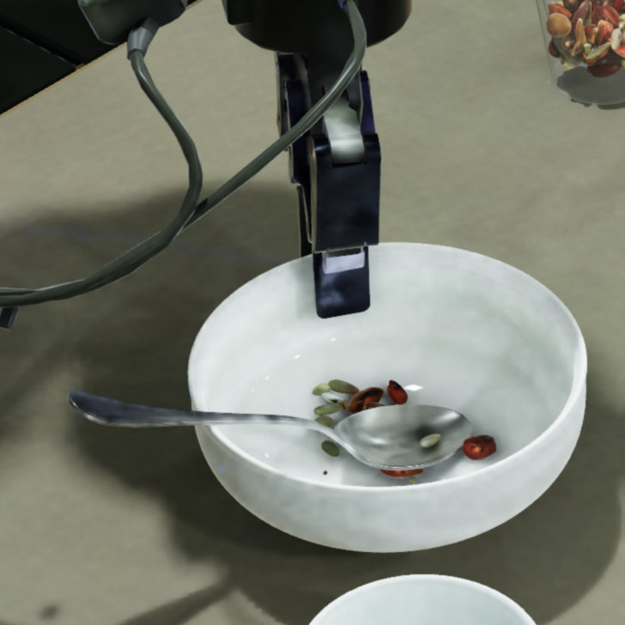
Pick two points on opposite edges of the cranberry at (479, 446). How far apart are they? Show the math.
Real span ≈ 1.4 cm
Opposite edges: (461, 449), (496, 445)
Span in pixels = √((496 − 461)² + (449 − 445)²) = 35 px
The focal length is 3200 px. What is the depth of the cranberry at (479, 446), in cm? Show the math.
Depth = focal length × real span / span in pixels = 3200 × 1.4 / 35 = 128.0 cm
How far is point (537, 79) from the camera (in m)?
1.584
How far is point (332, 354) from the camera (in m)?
1.379
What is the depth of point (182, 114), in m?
1.583
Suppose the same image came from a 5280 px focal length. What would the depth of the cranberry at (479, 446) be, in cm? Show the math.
Depth = focal length × real span / span in pixels = 5280 × 1.4 / 35 = 211.2 cm
